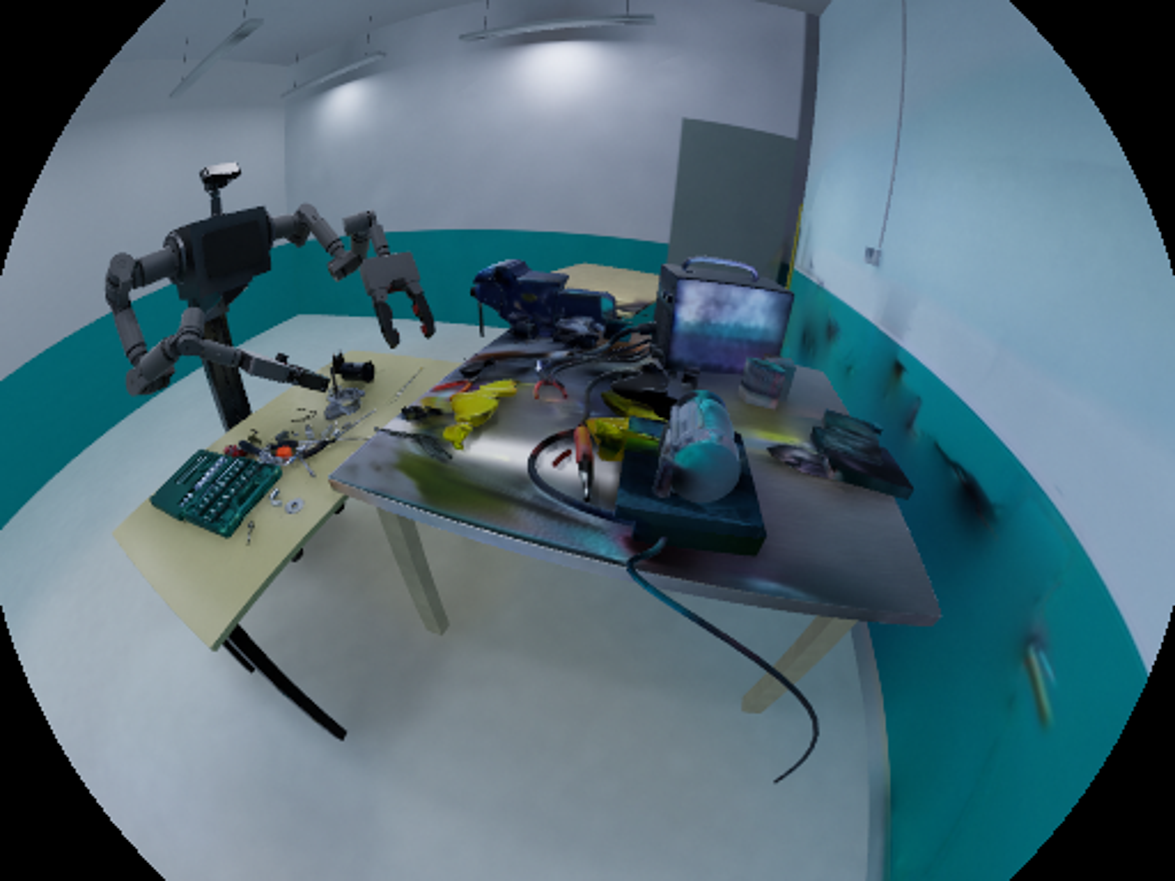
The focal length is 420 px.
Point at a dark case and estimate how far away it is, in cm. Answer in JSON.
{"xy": [861, 464], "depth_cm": 90.2}
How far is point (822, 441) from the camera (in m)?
0.967
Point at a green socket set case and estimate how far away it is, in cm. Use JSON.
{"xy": [253, 487], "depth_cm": 78.7}
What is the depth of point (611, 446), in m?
0.857
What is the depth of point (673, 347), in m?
1.251
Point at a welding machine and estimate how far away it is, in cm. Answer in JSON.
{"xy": [701, 322], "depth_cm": 120.9}
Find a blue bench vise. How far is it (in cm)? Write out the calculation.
Location: (535, 292)
Edge pixels: (543, 273), (543, 337)
Apparent span = 337 − 273 = 64 px
True span ≈ 24.5 cm
Distance = focal length × true span / apparent span = 420 × 24.5 / 64 = 160.8 cm
